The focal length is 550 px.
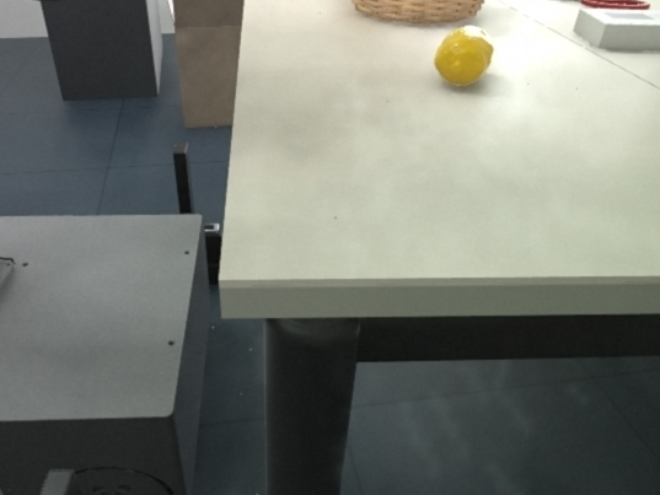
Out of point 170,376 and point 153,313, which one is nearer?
point 170,376

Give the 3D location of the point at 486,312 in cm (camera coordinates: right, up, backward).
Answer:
(8.5, -3.6, -31.1)

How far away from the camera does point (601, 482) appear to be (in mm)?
1096

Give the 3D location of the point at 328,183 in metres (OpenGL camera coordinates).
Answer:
(-0.001, 0.043, -0.369)

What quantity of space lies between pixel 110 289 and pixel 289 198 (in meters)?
0.735

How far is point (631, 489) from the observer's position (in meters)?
1.089

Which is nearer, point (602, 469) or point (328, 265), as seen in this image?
point (328, 265)

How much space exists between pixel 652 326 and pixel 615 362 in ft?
3.778

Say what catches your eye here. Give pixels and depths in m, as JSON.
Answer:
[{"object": "yellow fruit", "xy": [455, 68], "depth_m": 0.513}]

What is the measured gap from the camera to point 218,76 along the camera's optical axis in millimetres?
2221

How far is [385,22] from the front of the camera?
737mm

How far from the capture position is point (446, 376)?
1281 mm

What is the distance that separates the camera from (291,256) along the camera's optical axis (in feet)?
0.984

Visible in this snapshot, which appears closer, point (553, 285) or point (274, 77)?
point (553, 285)

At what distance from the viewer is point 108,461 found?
2.645 ft

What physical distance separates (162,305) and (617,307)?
2.555ft

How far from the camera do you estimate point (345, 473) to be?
3.483 feet

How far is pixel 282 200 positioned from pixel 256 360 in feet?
3.229
